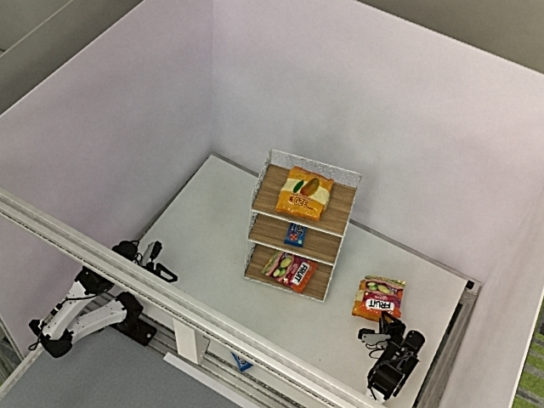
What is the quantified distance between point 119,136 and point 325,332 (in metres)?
0.944

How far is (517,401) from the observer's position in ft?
9.715

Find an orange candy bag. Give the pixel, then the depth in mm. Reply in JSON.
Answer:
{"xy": [303, 199], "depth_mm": 1990}

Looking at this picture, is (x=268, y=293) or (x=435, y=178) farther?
(x=268, y=293)

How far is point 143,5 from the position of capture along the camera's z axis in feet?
5.878

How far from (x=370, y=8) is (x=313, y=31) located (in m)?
0.220

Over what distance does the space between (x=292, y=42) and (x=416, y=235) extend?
85.6cm

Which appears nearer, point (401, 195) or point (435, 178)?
point (435, 178)

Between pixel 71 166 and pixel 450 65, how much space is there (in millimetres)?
1097

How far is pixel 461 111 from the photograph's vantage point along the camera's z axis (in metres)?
1.938

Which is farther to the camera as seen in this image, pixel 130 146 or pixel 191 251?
pixel 191 251

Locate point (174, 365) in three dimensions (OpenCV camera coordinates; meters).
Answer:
(-0.314, 0.522, 2.133)

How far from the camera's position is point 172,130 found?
7.593 feet

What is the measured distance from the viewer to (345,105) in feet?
7.070

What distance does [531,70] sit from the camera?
5.686 ft

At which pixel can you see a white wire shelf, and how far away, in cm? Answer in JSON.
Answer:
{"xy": [318, 229], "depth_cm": 201.5}

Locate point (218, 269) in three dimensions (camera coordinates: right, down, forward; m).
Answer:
(-0.190, 0.236, 2.373)

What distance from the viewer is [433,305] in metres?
2.351

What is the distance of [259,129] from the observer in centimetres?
246.0
